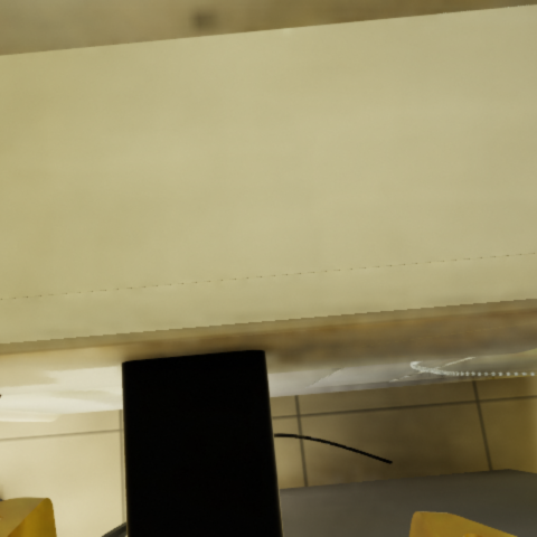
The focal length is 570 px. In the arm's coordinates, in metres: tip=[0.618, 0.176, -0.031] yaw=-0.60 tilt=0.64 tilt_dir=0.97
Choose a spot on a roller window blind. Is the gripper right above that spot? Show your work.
Roller window blind: pixel (413, 364)
Going straight down, the gripper lands at: (229, 510)
Gap right in the image ≈ 0.108 m
Gap up in the image ≈ 0.055 m
Image right, in the arm's axes = (cos(yaw), sin(yaw)) = (cos(-0.60), sin(-0.60)) = (0.825, -0.565)
Image up, in the arm's axes = (-sin(yaw), cos(yaw)) = (0.565, 0.825)
Move = gap right * image right + gap up * image up = 0.108 * (0.825, -0.565) + 0.055 * (0.565, 0.825) = (0.120, -0.016) m
Goal = tip + move = (0.618, 0.176) + (0.120, -0.016) = (0.738, 0.160) m
Length of the move = sqrt(0.120^2 + (-0.016)^2) = 0.121 m
Lined up (within 0.02 m)? 0.121 >= 0.02, so no
